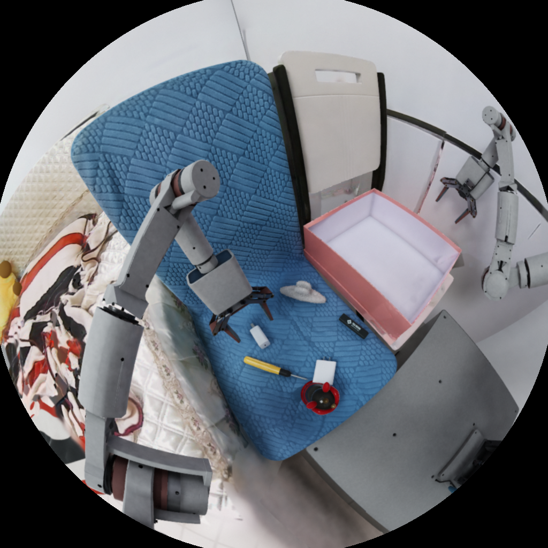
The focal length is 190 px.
The distance between the camera and the pink open box at pixel column 388, row 248 comes out to 53.2 centimeters.
The distance separating the pink open box at pixel column 388, row 248 and the yellow handled screwdriver at pixel column 248, row 358 is roughly 51.0 centimeters.
The straight-line distance between the spot at pixel column 292, row 400 and the spot at pixel column 249, row 336 is 18.6 centimeters.
Weighing the yellow handled screwdriver at pixel column 248, row 358 against the spot at pixel column 376, row 256 for camera distance, the nearer is the yellow handled screwdriver at pixel column 248, row 358.
The depth at the spot at pixel column 249, row 336 is 45.8 centimeters.
The z-distance from the camera to the spot at pixel column 292, row 400 is 35.6 centimeters.
